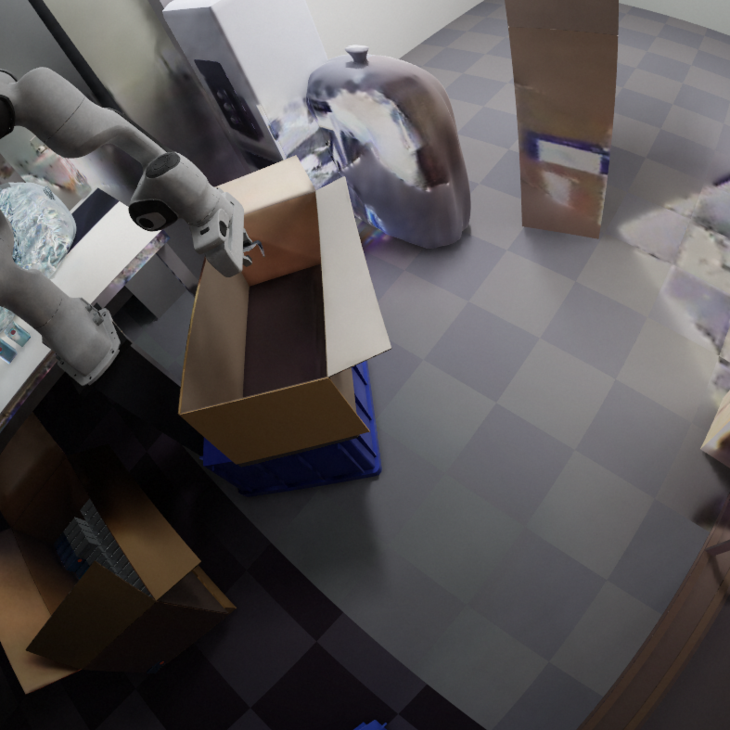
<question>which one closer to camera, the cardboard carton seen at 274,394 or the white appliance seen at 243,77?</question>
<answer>the cardboard carton</answer>
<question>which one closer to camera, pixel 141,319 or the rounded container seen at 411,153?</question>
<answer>the rounded container seen at 411,153</answer>
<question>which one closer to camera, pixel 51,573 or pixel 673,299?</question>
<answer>pixel 51,573</answer>
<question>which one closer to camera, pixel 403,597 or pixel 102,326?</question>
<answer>pixel 102,326</answer>
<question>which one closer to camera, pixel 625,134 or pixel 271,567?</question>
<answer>pixel 271,567</answer>
